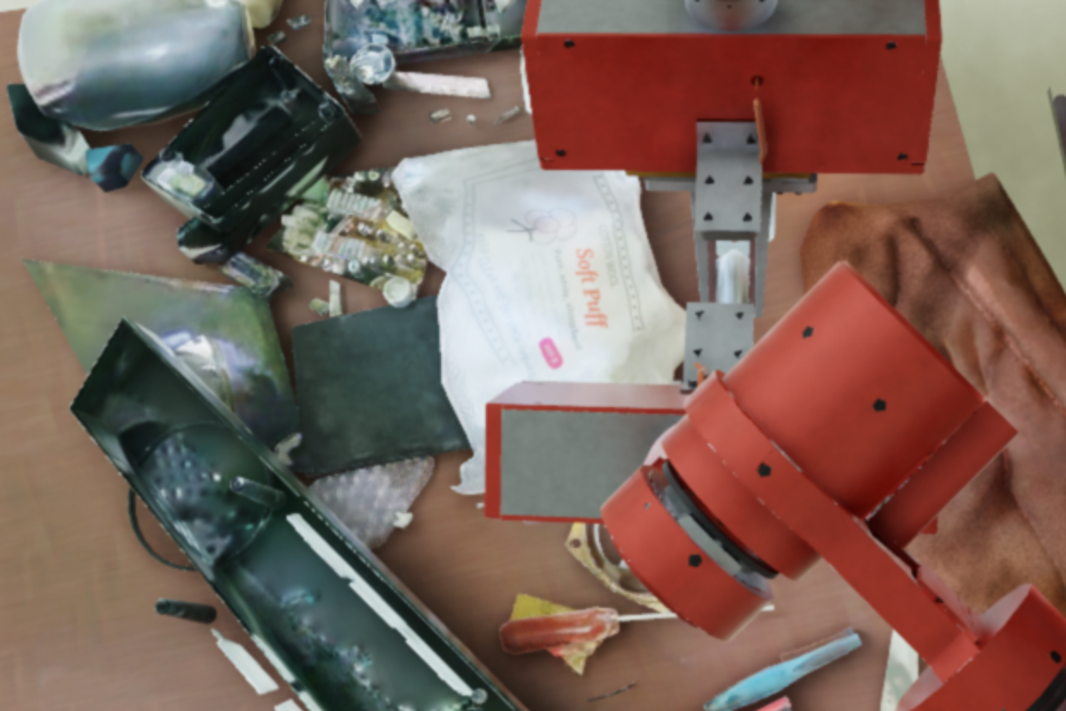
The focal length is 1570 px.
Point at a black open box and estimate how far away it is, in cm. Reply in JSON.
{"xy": [217, 158], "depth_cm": 93.7}
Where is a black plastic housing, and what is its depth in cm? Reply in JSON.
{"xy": [294, 548], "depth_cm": 85.9}
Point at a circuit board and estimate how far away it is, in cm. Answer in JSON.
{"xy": [363, 237], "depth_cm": 91.9}
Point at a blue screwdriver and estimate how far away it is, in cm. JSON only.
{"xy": [759, 684], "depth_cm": 81.9}
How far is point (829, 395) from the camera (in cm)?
39.5
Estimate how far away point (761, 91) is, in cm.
62.6
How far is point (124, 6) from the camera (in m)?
0.89
